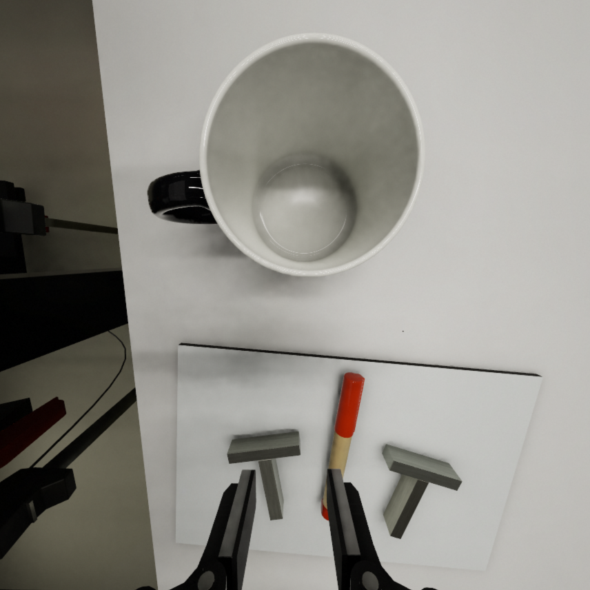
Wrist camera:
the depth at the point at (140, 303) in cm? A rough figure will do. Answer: It's about 19 cm away.
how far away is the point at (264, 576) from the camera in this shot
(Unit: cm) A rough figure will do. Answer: 24 cm, roughly.
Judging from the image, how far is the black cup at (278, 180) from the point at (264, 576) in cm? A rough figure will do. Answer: I'd say 38 cm.
